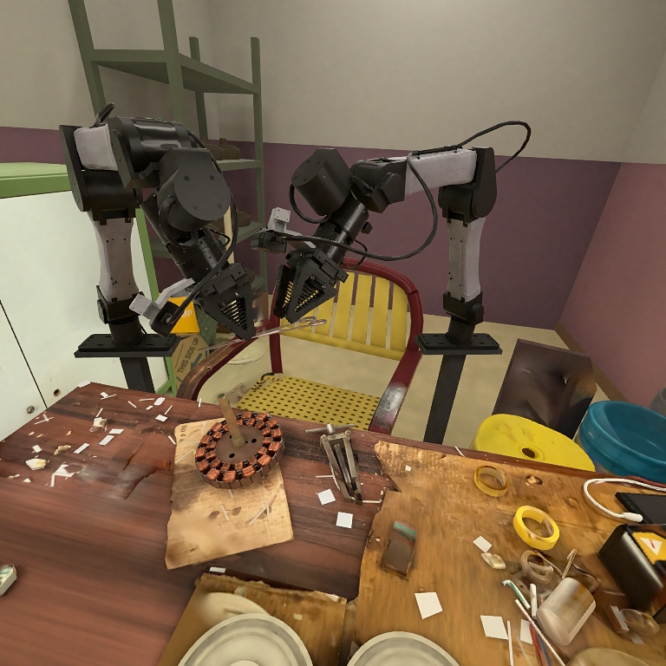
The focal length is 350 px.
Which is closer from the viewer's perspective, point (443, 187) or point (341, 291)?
point (443, 187)

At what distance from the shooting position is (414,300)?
1.06 meters

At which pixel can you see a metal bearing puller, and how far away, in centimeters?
(327,442), 55.5 centimeters

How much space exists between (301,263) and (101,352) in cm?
59.6

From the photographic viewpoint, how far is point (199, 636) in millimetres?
347

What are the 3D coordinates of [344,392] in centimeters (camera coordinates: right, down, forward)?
(3.9, 20.0, 116.8)

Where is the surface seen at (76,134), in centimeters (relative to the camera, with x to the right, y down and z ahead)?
(-37.0, -28.6, 50.1)

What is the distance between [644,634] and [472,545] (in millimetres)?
176

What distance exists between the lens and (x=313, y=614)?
14.48 inches

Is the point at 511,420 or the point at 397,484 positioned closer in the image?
the point at 397,484

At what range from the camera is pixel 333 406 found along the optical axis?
1105 mm

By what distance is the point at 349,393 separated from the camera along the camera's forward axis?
116.5 cm

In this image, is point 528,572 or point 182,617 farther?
point 528,572

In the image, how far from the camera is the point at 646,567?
0.38 meters

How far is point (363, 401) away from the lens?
44.57 inches

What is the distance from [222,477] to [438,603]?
0.31m

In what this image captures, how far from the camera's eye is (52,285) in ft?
3.32

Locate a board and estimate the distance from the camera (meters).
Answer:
[322, 623], 0.361 meters

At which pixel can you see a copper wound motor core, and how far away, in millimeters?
(245, 457), 511 millimeters
